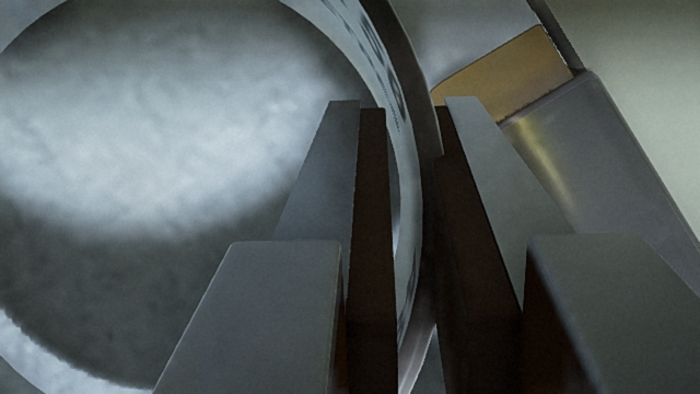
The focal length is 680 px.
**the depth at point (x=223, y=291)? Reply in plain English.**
Maybe 3.3cm.

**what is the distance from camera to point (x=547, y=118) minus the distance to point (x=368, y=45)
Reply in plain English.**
About 4.4cm further away.

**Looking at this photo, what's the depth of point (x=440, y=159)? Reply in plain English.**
Estimated at 6.4cm.

